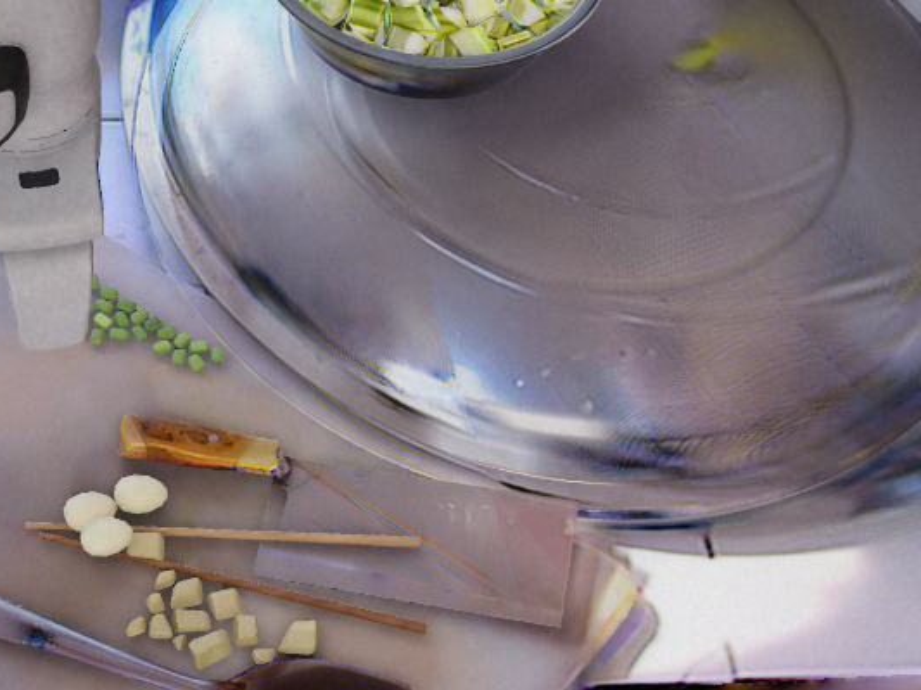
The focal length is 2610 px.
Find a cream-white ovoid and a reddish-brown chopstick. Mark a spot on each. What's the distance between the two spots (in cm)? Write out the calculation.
Cream-white ovoid: at (104, 540), depth ≈ 155.1 cm
Reddish-brown chopstick: at (405, 625), depth ≈ 154.8 cm
Difference in the image plane ≈ 18.5 cm
Depth difference = 155.1 - 154.8 = 0.3 cm
Straight-line distance = √(difference in the image plane² + depth difference²) = √(18.5² + 0.3²) = 18.5 cm
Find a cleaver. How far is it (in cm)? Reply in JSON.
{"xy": [517, 575], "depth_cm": 157.8}
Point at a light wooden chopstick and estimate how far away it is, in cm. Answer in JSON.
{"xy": [282, 536], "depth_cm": 157.5}
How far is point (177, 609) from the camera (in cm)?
154.3
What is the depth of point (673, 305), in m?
1.651
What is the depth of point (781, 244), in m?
1.690
